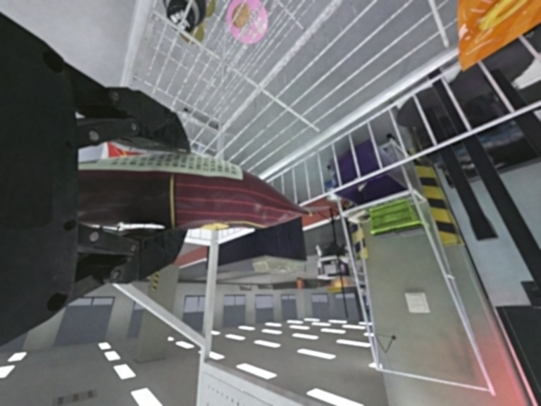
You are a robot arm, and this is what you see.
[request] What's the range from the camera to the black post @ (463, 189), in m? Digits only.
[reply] 1.092
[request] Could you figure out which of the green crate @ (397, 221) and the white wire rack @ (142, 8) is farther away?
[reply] green crate
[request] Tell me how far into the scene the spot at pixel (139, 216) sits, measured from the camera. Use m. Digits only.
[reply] 0.142
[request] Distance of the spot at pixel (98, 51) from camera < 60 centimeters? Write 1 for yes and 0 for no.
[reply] 0
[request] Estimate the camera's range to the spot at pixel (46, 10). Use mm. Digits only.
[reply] 854
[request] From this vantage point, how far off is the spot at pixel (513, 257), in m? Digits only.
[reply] 1.294
